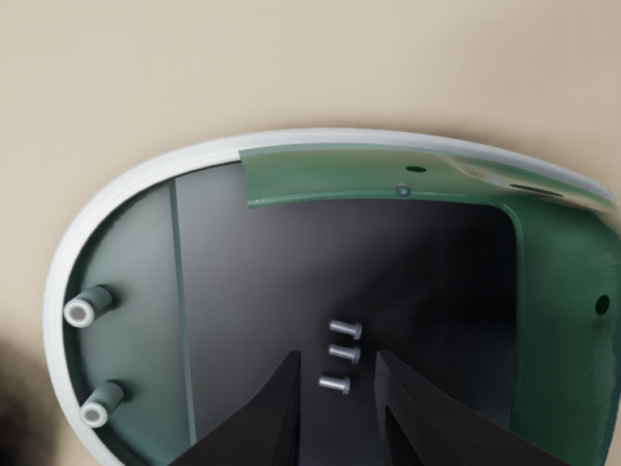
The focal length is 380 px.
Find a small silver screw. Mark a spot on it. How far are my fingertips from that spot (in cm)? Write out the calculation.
Where the fingertips would meet: at (338, 369), depth ≈ 10.8 cm
Small silver screw: at (356, 329), depth ≈ 12.1 cm
Forward = object depth − fingertip depth = 12.1 − 10.8 = 1.3 cm
Right of the fingertips ≈ 0.7 cm
Down from the fingertips ≈ -0.8 cm
Straight-line distance = √(forward² + right² + down²) = √(1.3² + 0.7² + (-0.8)²) = 1.7 cm
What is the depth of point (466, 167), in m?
0.104
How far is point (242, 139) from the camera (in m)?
0.112
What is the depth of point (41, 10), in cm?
13.4
